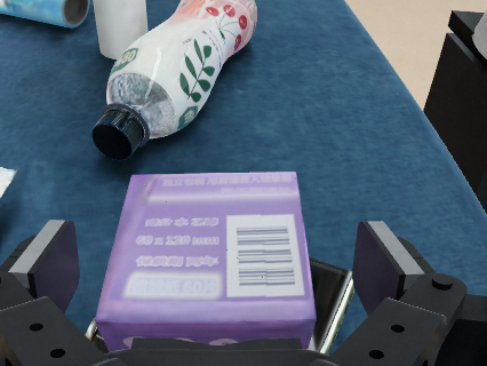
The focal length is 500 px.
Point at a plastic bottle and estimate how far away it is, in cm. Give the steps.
Position in the image: (186, 53)
Edge pixels: (148, 32), (213, 85)
Apparent size = √((213 − 148)² + (85 − 32)²) = 84 px
Real size ≈ 6.0 cm
Distance from the camera = focal length × real size / apparent size = 500 × 6.0 / 84 = 35.7 cm
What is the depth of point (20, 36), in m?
0.474
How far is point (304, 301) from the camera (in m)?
0.153
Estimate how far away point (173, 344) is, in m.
0.088
